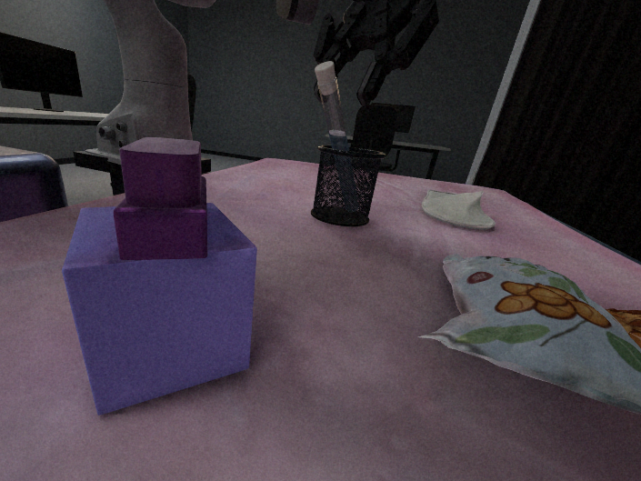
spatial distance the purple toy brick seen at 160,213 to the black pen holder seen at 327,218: 31.7 centimetres
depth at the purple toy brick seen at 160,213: 9.0 centimetres
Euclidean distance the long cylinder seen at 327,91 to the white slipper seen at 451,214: 28.7 centimetres
